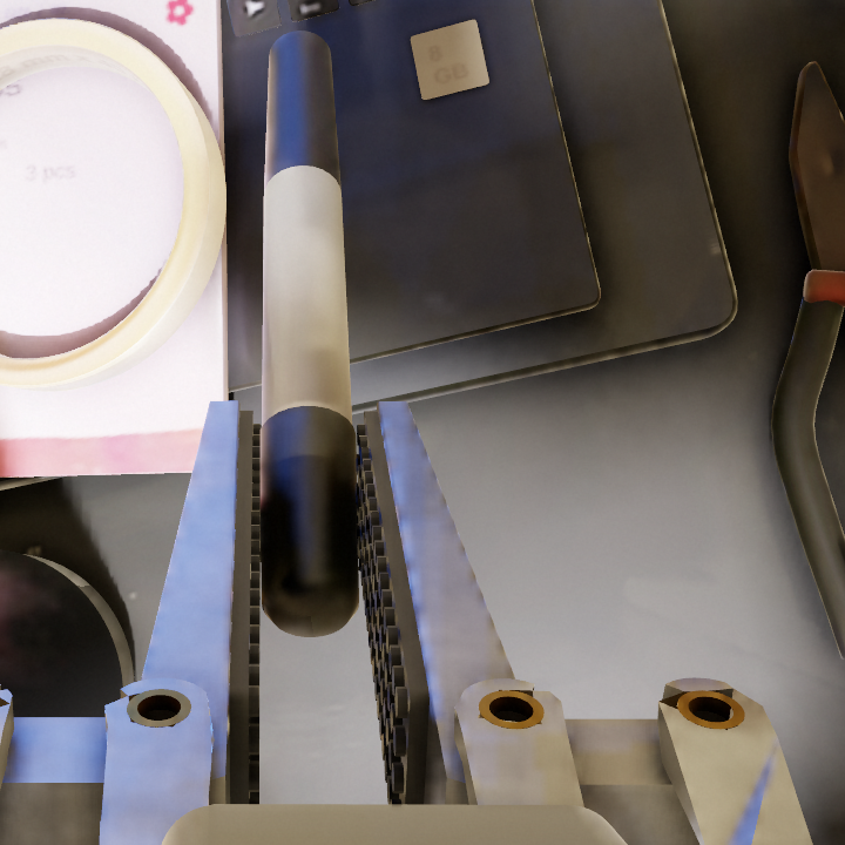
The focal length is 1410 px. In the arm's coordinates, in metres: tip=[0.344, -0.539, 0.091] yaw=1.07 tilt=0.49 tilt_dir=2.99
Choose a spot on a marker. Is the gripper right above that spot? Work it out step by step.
Marker: pixel (305, 109)
Spot straight below the gripper: (314, 476)
Gap right in the image ≈ -0.008 m
Gap up in the image ≈ 0.070 m
Image right, in the arm's axes = (cos(yaw), sin(yaw)) = (cos(1.07), sin(1.07)) = (0.480, 0.877)
Image up, in the arm's axes = (-sin(yaw), cos(yaw)) = (-0.877, 0.480)
Move = gap right * image right + gap up * image up = -0.008 * (0.480, 0.877) + 0.070 * (-0.877, 0.480) = (-0.065, 0.027) m
Goal = tip + move = (0.344, -0.539) + (-0.065, 0.027) = (0.279, -0.512) m
Length of the move = sqrt((-0.065)^2 + 0.027^2) = 0.070 m
Lined up (within 0.02 m)? 0.070 >= 0.02, so no
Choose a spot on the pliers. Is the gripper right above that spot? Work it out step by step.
Pliers: pixel (830, 167)
Spot straight below the gripper: (314, 476)
Gap right in the image ≈ 0.114 m
Gap up in the image ≈ 0.083 m
Image right, in the arm's axes = (cos(yaw), sin(yaw)) = (cos(1.07), sin(1.07)) = (0.480, 0.877)
Image up, in the arm's axes = (-sin(yaw), cos(yaw)) = (-0.877, 0.480)
Move = gap right * image right + gap up * image up = 0.114 * (0.480, 0.877) + 0.083 * (-0.877, 0.480) = (-0.018, 0.140) m
Goal = tip + move = (0.344, -0.539) + (-0.018, 0.140) = (0.326, -0.399) m
Length of the move = sqrt((-0.018)^2 + 0.140^2) = 0.141 m
Lined up (within 0.02 m)? 0.141 >= 0.02, so no
